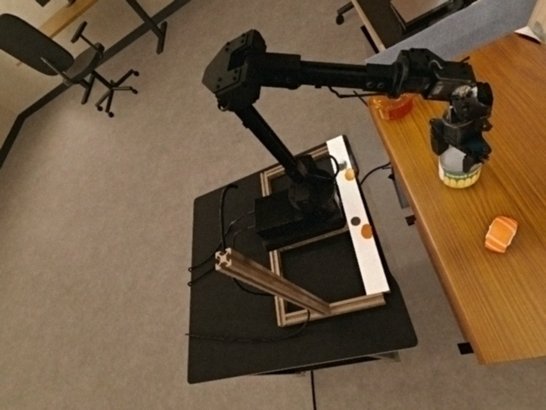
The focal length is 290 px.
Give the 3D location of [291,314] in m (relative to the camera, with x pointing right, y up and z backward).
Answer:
(0.039, -0.228, -0.611)

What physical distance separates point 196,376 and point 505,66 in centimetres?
94.7

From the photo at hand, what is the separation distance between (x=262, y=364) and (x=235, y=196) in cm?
44.6

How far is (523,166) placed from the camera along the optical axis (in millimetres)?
515

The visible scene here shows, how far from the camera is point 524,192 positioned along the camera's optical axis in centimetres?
49.7

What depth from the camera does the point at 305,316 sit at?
597mm

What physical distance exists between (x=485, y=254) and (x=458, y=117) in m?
0.240

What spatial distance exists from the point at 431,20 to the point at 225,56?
2.136ft

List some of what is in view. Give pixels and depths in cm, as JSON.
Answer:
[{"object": "orange salmon sushi", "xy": [494, 237], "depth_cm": 47.1}, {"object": "clear orange pot", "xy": [386, 114], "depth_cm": 66.6}]

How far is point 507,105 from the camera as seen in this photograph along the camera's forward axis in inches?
22.63

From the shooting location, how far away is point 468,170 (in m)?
0.466

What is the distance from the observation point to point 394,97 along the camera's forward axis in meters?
0.364

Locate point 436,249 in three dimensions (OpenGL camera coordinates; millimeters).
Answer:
(290, -79, -521)

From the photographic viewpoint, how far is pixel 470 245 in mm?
500

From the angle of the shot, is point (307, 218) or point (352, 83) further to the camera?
point (307, 218)

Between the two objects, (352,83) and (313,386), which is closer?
(352,83)

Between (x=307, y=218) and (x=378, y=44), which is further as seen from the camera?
(x=378, y=44)

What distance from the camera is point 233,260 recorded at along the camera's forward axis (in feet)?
1.029
